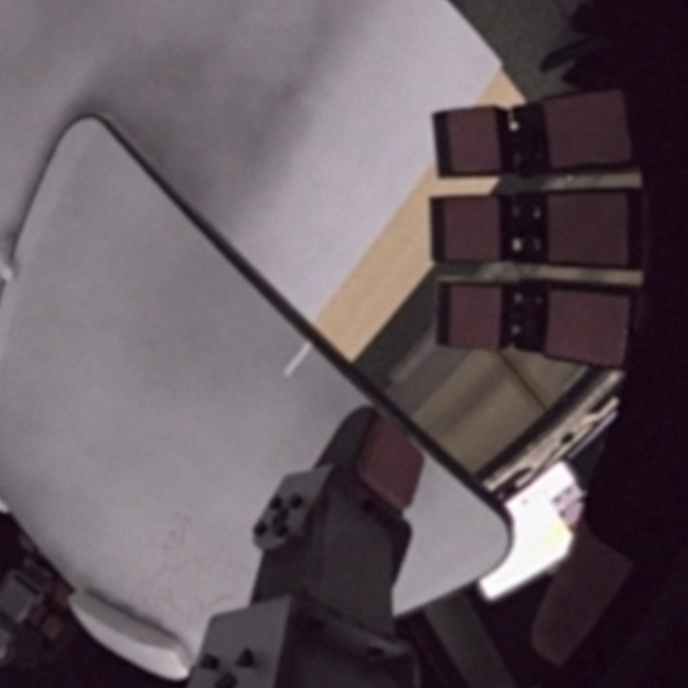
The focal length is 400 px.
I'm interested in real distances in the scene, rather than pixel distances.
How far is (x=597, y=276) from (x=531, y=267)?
11.48 inches

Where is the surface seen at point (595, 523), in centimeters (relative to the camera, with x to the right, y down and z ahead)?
(1.3, 1.0, 1.7)

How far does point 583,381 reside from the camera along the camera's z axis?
0.835 metres

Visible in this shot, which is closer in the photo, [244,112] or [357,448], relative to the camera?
[357,448]

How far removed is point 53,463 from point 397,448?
247mm

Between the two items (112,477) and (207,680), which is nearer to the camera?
(207,680)

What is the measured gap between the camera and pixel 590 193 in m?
0.110

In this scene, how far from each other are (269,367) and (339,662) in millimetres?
106

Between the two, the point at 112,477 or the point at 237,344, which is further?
the point at 112,477

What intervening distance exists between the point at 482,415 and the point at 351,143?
56.20 inches

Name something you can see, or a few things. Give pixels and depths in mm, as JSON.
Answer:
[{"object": "white whiteboard eraser", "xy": [154, 646], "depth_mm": 225}]

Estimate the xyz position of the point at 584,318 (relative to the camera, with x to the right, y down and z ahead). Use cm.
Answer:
(8.2, -0.5, 11.9)

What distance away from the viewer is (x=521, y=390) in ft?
4.553

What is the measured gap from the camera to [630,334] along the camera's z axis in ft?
0.362

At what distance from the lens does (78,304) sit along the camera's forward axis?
0.170 metres

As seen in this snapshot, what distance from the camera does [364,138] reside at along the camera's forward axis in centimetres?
24.5

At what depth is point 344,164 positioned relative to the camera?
254 millimetres

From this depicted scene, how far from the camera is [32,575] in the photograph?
0.833ft
